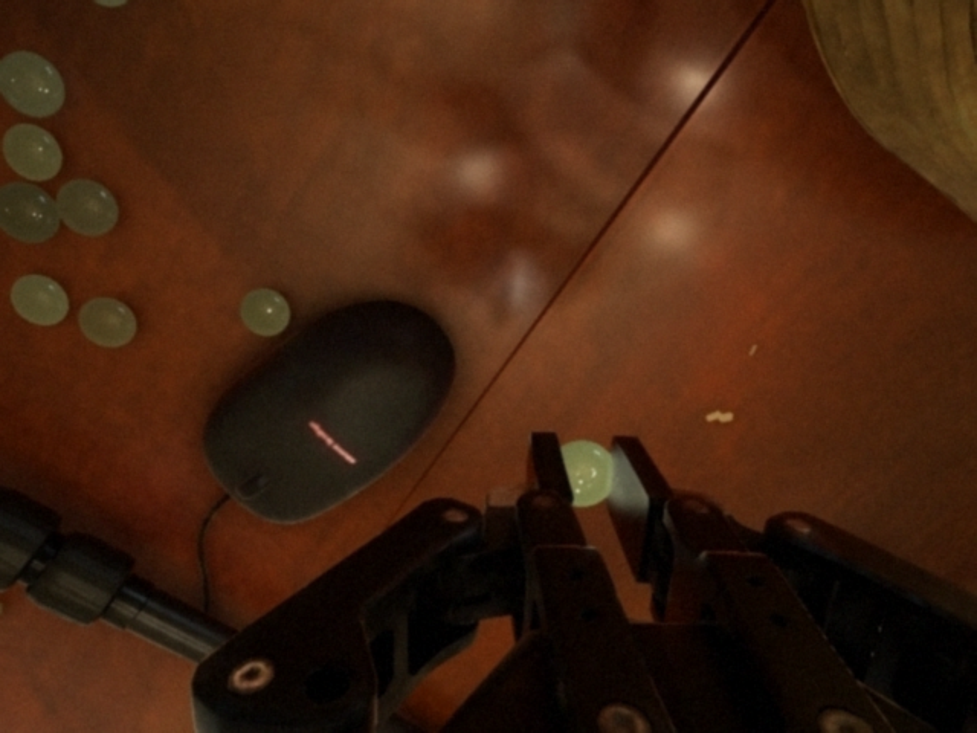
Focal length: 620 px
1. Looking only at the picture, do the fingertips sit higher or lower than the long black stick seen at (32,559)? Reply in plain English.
The fingertips are higher in the picture.
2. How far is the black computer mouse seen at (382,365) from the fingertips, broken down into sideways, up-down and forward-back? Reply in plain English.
The fingertips will meet the black computer mouse after a gripper-frame move of 6.1 centimetres left, 1.6 centimetres up and 5.4 centimetres forward.
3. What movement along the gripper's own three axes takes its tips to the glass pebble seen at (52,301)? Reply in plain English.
Reaching the glass pebble seen at (52,301) means the fingers travel 18.0 centimetres left, 3.7 centimetres up and 6.6 centimetres forward.
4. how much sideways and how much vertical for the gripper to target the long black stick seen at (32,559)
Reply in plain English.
Along its own axes, the gripper should go toward the long black stick by 19.5 centimetres left and 5.8 centimetres down.
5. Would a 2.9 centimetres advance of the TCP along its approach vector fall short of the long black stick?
yes
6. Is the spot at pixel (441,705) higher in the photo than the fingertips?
No.
